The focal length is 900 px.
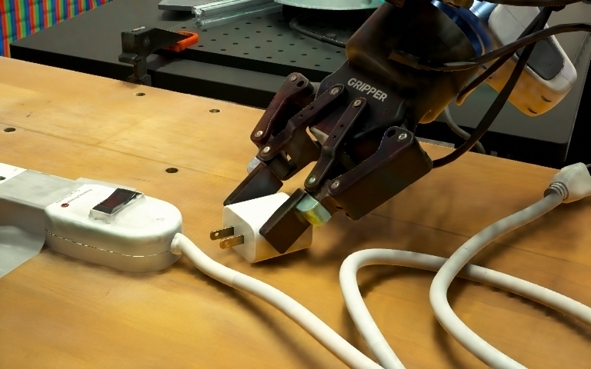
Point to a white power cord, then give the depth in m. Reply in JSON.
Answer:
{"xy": [574, 177], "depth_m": 0.631}

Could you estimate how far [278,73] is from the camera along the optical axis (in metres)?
0.860

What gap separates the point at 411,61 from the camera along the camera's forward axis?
0.531m

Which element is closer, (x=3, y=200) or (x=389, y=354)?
(x=389, y=354)

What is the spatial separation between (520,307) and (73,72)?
20.91 inches

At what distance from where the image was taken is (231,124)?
0.766 meters

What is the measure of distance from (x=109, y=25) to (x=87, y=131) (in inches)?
11.67

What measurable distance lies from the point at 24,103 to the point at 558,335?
1.682 ft

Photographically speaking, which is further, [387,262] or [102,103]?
[102,103]

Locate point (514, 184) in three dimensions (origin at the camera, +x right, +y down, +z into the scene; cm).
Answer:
(16.3, 0.0, 67.3)

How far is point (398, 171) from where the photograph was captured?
0.522m

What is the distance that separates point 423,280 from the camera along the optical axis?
54.3cm

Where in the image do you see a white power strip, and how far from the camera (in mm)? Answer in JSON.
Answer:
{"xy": [122, 243], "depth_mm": 530}

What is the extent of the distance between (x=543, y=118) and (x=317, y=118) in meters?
0.285

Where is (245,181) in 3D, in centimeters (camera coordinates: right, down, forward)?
(-3.2, -0.2, 57.6)

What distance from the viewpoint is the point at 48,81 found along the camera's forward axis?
0.852 m

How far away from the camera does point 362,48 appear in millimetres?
553

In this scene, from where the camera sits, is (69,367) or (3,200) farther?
(3,200)

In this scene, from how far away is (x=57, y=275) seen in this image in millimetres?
535
